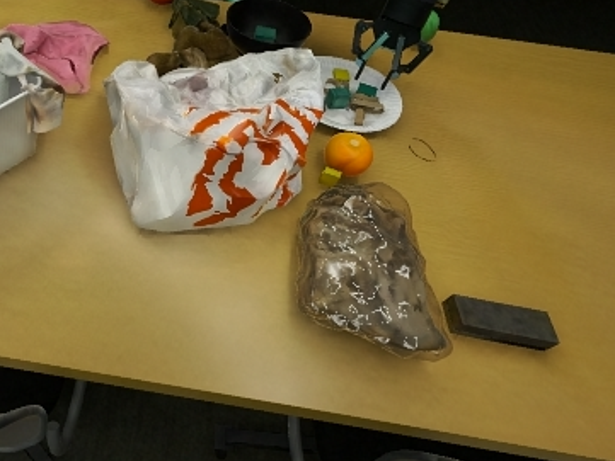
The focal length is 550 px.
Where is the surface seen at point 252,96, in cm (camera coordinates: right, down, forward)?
(-10.0, -24.2, 101.1)

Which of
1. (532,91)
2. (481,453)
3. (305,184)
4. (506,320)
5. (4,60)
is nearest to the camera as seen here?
(4,60)

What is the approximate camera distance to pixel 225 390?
71.3cm

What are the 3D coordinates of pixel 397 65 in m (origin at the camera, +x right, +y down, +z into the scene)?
(0.149, -0.304, 1.101)

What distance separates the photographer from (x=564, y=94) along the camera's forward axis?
1356 millimetres

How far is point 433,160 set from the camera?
110.4 centimetres

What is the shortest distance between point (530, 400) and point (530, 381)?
0.027 meters

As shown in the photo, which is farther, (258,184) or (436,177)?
(436,177)

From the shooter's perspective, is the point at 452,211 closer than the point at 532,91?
Yes

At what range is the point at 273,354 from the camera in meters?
0.765

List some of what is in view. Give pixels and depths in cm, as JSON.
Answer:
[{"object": "dark rectangular block", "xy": [515, 325], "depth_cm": 88.9}]

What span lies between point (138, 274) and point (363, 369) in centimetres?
31.4

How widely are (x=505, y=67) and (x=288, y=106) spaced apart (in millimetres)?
659

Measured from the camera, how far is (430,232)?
0.992 meters

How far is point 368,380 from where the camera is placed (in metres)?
0.795

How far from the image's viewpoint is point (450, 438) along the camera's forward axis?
806 mm

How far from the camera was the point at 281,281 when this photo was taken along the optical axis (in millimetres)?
838

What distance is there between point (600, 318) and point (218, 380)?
0.570 meters
